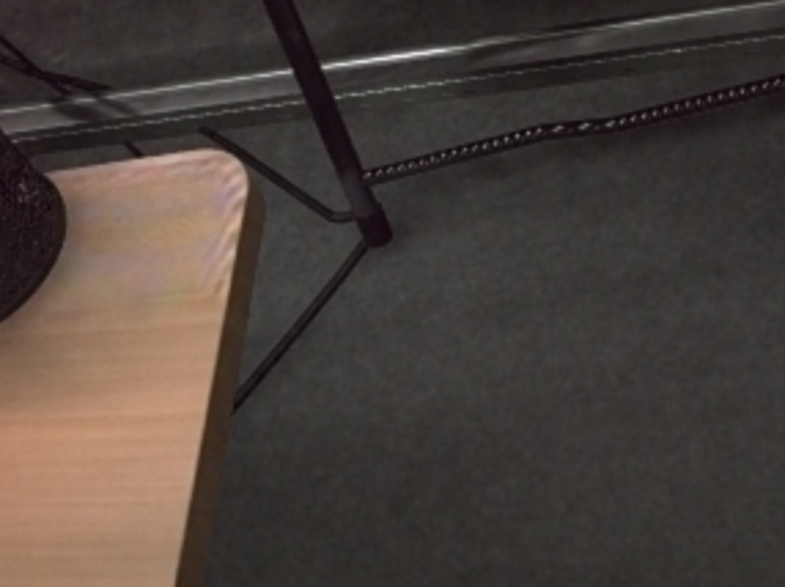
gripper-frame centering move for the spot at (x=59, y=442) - 18.8 cm left / 22.1 cm down
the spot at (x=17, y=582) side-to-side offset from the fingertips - 18.8 cm left
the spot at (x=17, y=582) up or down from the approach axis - down
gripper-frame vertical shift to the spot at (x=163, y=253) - 18.5 cm down
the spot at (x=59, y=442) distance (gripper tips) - 42.1 cm
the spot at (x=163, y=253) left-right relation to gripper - left
